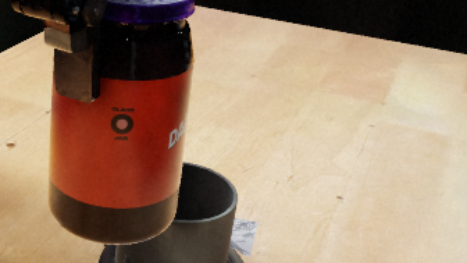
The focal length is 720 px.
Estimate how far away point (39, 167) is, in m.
0.646
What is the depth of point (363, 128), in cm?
74.6
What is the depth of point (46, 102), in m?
0.774
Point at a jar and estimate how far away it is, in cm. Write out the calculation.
Pixel: (124, 194)
Endpoints: (50, 127), (186, 134)
Size in pixels = √((186 − 50)² + (134 − 127)²) = 136 px
Actual size ≈ 7.0 cm
Depth = focal length × actual size / size in pixels = 720 × 7.0 / 136 = 37.1 cm
